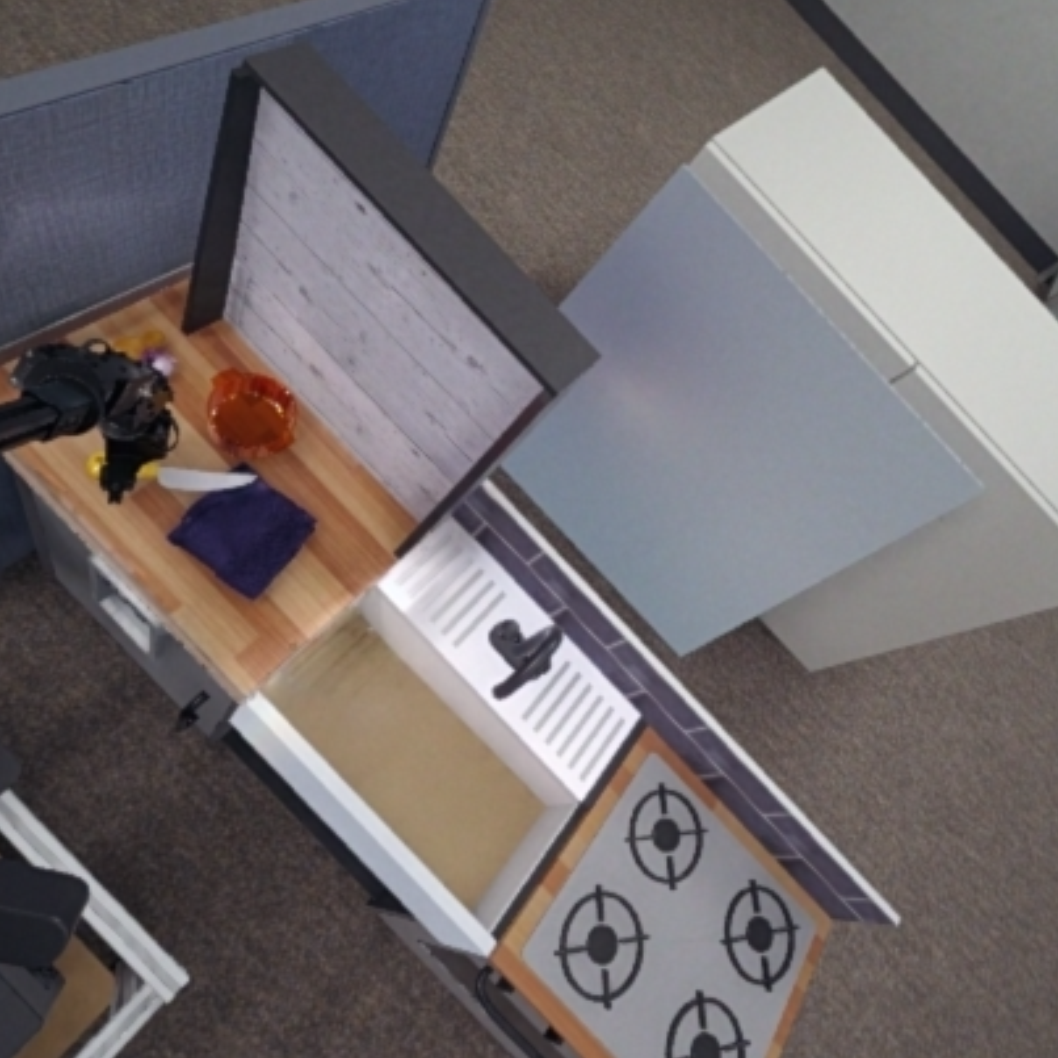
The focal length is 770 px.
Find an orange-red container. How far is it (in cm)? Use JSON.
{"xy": [237, 400], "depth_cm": 82.9}
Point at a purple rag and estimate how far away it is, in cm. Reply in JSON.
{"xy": [261, 518], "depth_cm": 78.4}
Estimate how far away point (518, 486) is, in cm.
156.8
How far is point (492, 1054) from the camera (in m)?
1.135
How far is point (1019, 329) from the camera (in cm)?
133.2
